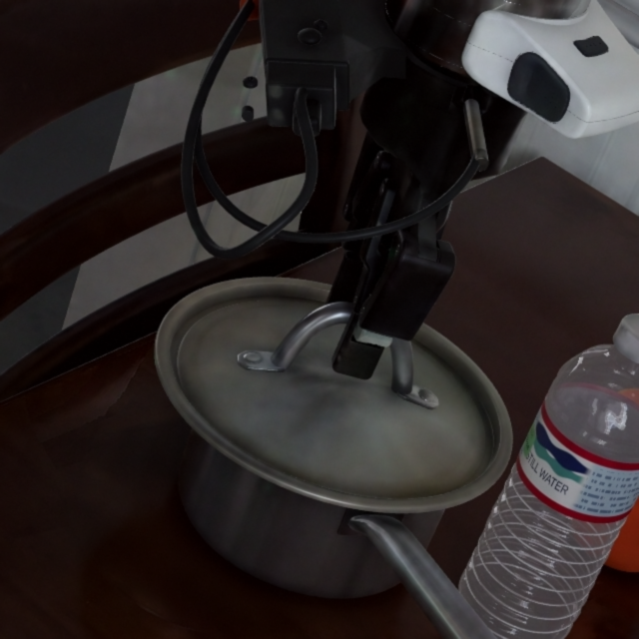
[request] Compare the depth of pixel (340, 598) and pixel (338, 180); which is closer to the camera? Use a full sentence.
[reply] The nearer to the camera, of pixel (340, 598) and pixel (338, 180), is pixel (340, 598).
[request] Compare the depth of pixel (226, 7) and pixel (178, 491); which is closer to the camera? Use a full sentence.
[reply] The nearer to the camera, of pixel (226, 7) and pixel (178, 491), is pixel (178, 491).
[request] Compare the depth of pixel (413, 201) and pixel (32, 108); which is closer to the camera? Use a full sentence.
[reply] The nearer to the camera, of pixel (413, 201) and pixel (32, 108), is pixel (413, 201).
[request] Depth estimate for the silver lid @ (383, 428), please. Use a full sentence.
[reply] In this image, the depth of the silver lid @ (383, 428) is roughly 104.8 centimeters.
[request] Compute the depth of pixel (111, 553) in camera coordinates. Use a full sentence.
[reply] From the lens, pixel (111, 553) is about 104.7 centimeters away.
